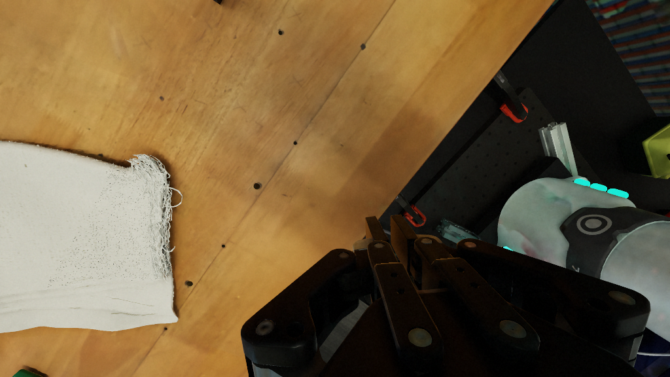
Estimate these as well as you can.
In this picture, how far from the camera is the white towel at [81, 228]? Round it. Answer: roughly 28 centimetres
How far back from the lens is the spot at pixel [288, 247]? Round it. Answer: roughly 33 centimetres
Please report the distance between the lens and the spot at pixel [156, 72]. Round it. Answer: roughly 26 centimetres
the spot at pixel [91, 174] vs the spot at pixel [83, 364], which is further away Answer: the spot at pixel [83, 364]
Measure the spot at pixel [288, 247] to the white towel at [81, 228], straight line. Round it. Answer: roughly 23 centimetres
